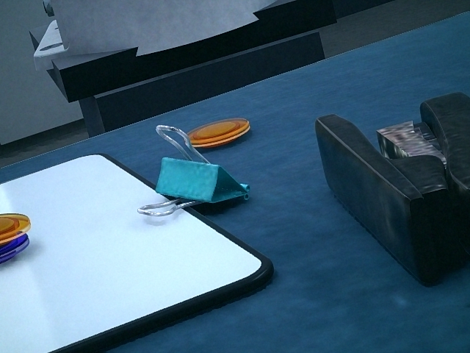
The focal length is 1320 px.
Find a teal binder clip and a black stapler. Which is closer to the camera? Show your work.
Teal binder clip: pixel (178, 184), depth ≈ 50.6 cm
Black stapler: pixel (421, 162), depth ≈ 41.1 cm
Comparison: 41.1 < 50.6
Closer: black stapler
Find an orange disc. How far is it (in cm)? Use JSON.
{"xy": [239, 126], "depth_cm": 59.2}
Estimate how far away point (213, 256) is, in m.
0.44
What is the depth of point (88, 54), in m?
0.80
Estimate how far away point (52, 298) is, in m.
0.44
